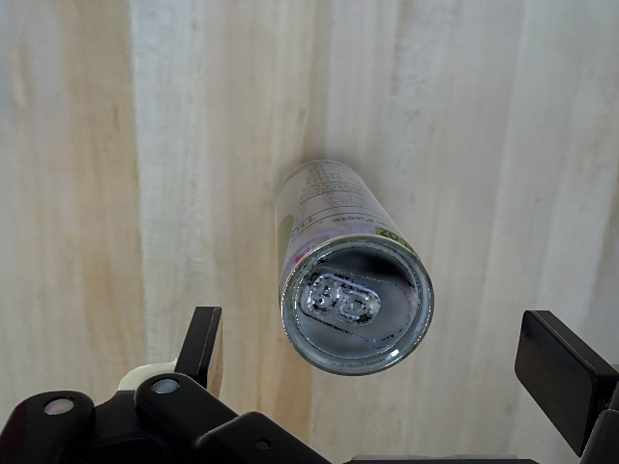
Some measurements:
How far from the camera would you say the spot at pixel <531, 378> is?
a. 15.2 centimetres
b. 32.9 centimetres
a
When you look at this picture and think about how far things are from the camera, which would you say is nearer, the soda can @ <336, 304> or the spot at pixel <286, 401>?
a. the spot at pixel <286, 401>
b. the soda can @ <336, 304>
b
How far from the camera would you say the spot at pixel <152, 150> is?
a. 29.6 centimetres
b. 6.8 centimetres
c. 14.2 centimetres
a
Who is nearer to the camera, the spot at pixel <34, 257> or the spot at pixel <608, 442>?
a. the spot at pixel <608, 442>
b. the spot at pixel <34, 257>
a
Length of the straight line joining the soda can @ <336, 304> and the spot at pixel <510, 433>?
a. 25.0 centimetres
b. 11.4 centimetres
a
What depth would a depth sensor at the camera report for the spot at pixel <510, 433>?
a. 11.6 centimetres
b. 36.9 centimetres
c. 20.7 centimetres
b
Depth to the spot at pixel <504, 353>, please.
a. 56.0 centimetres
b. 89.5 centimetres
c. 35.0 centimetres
c
